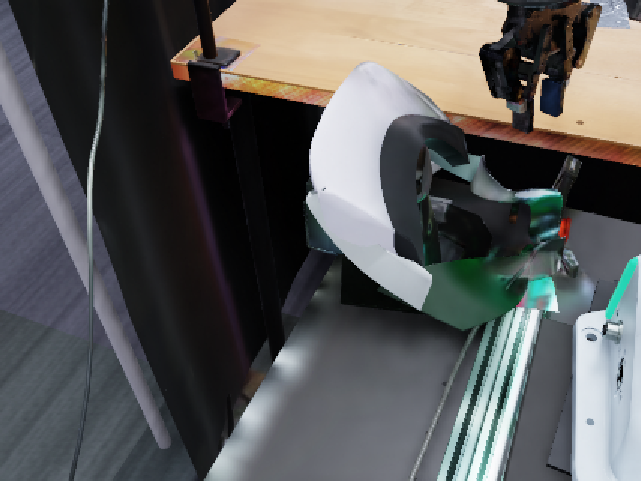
viewer distance to the curved shell at pixel column 398, row 121 (centimeters): 52.9
larger camera distance the spot at pixel column 290, row 248 or the spot at pixel column 239, row 193: spot at pixel column 290, row 248
farther from camera (the spot at pixel column 242, row 331 vs the spot at pixel column 9, row 263): spot at pixel column 9, row 263
estimated 3D distance, the spot at pixel column 242, row 331 to the curved shell at pixel column 398, row 121 (centimeters): 101.5
the spot at pixel column 152, row 241 distance from viewpoint (centimeters): 100.6
